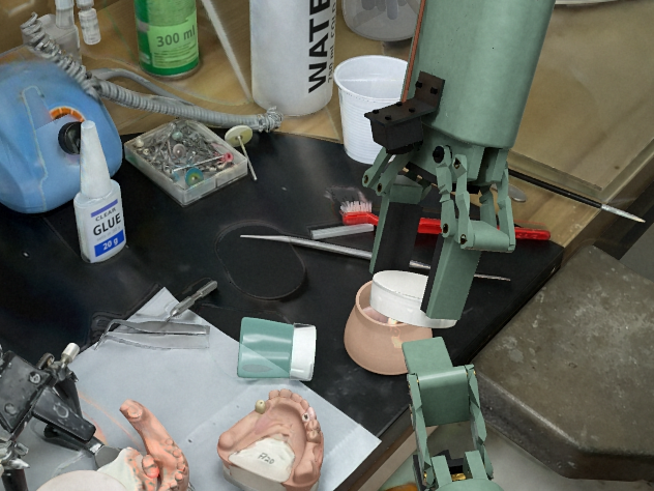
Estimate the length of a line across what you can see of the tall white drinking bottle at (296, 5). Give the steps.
Actual size ≈ 7.7 cm
Edges: (249, 5), (336, 5)
Size in pixels = 336 − 249 = 87 px
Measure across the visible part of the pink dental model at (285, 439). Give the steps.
Actual size ≈ 6.6 cm
Edges: (218, 439), (323, 439)
Size in pixels = 323 − 218 = 105 px
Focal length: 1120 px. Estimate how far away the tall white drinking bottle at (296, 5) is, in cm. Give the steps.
Distance = focal length × actual size ÷ size in pixels = 1120 × 7.7 ÷ 87 = 99.1 cm
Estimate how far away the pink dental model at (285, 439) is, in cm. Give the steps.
Distance = focal length × actual size ÷ size in pixels = 1120 × 6.6 ÷ 105 = 70.4 cm
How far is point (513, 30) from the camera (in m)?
0.62
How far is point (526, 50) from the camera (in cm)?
62.8
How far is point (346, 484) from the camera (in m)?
0.73
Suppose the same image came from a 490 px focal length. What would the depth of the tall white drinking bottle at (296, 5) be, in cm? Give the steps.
Distance = focal length × actual size ÷ size in pixels = 490 × 7.7 ÷ 87 = 43.4 cm
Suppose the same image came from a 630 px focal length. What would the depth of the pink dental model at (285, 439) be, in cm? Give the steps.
Distance = focal length × actual size ÷ size in pixels = 630 × 6.6 ÷ 105 = 39.6 cm
